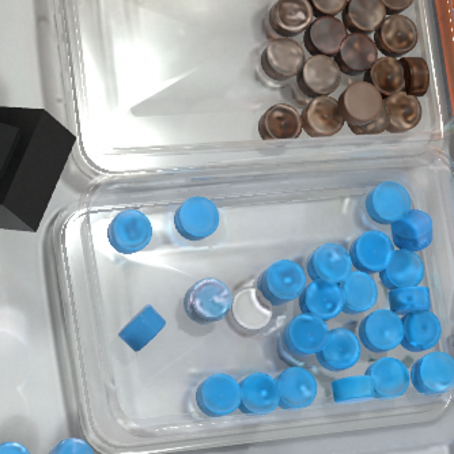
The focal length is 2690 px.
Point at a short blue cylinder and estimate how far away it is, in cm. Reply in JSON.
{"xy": [320, 299], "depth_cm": 120.6}
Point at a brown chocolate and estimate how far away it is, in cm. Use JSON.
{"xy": [320, 37], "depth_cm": 123.2}
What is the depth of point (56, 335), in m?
1.185
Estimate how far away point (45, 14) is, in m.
1.217
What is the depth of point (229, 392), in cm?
118.6
